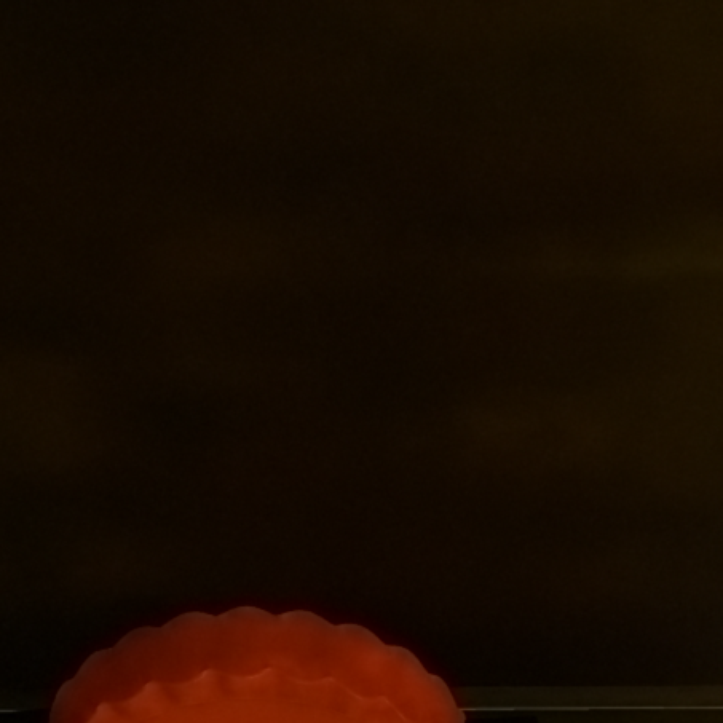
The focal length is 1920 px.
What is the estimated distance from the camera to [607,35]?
24.7 centimetres

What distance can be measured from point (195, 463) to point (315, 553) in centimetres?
1.9

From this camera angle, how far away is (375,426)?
244 mm

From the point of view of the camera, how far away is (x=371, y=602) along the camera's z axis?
243mm

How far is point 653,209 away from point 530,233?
0.053 ft

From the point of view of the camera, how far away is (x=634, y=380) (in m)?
0.24

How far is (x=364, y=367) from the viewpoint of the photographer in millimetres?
245

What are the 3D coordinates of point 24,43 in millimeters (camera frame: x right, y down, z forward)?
(-44, -41, 247)

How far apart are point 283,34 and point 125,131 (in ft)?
0.08

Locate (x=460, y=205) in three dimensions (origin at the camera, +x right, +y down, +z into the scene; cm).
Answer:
(1.3, -2.0, 24.6)

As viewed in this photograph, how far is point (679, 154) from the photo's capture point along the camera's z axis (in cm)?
24.6

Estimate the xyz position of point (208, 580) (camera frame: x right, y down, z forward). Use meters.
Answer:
(-0.019, 0.027, 0.243)

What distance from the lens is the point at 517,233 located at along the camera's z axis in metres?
0.24

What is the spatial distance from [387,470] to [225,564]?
23mm

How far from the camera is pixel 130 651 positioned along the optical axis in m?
0.14

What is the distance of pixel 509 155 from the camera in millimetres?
246
